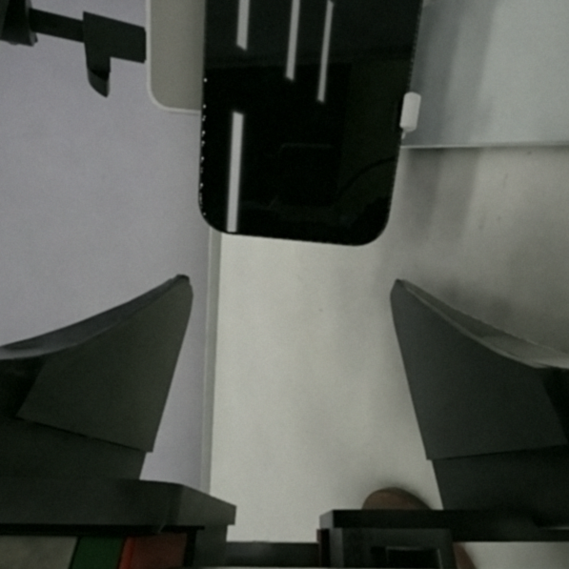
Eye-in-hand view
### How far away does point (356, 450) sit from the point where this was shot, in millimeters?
245

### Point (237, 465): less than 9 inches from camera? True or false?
false

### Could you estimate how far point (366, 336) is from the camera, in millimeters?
226

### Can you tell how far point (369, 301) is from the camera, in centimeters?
22.0

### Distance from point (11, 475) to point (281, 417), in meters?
0.311

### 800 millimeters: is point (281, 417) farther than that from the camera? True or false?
false

